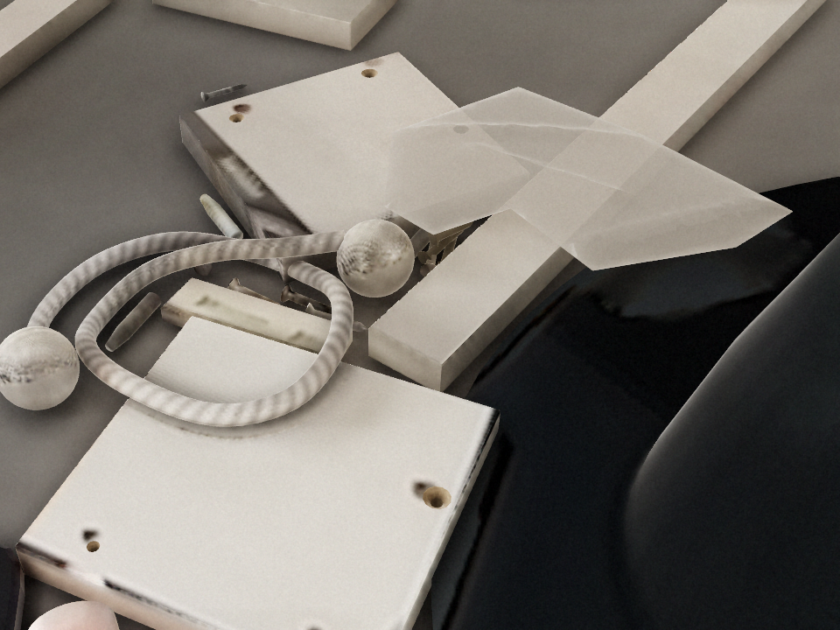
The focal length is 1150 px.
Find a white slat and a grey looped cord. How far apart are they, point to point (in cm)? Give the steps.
White slat: at (424, 328), depth: about 38.3 cm
Grey looped cord: at (362, 262), depth: about 39.6 cm
Gap in the image plane: about 3.0 cm
Depth gap = 39.6 - 38.3 = 1.3 cm
Total distance = sqrt(gap in the image plane^2 + depth gap^2) = sqrt(3.0^2 + 1.3^2) = 3.3 cm
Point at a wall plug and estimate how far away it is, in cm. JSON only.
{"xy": [228, 225], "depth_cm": 44.1}
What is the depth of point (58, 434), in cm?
37.5
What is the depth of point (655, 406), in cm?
36.5
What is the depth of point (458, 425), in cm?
35.1
